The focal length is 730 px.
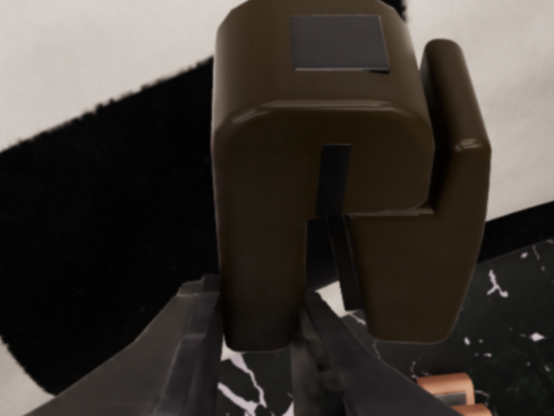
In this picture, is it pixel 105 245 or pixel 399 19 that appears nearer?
pixel 399 19

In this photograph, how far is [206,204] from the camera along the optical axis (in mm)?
222

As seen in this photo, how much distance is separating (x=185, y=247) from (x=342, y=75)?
0.472ft

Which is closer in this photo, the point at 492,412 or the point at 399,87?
the point at 399,87

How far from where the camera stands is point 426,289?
128 mm

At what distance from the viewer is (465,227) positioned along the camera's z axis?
0.115 m

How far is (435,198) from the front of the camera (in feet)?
0.362

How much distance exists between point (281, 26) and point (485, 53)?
0.119 meters

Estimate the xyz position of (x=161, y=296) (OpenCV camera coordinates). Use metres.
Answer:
(-0.039, 0.030, 0.247)

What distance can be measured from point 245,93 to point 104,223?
133 millimetres

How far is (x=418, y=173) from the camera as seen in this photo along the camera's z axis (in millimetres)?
104

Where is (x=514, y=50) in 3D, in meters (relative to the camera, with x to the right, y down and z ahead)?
(0.066, -0.044, 0.208)

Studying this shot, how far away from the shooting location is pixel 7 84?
190mm

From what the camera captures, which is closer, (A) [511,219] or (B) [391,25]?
(B) [391,25]

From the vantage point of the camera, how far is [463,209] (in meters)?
0.111

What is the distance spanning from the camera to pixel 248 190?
106 mm

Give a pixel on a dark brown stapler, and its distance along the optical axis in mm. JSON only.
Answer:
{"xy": [418, 197], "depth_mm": 108}
